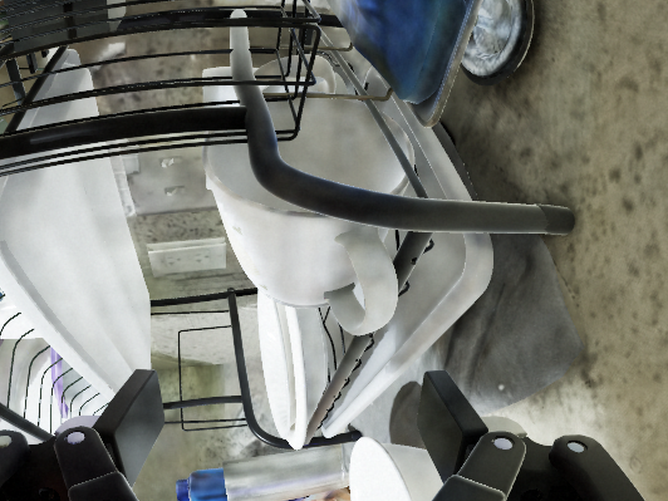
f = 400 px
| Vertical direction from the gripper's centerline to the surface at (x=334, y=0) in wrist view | Up. |
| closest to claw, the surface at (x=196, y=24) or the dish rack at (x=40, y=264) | The surface at (x=196, y=24). |
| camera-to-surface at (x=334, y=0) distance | 0.208 m. |
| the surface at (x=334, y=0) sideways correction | Right: 0.025 m. |
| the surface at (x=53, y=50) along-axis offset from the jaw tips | 0.200 m. |
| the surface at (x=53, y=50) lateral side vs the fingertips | Left. |
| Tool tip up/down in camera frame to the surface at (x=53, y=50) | Up. |
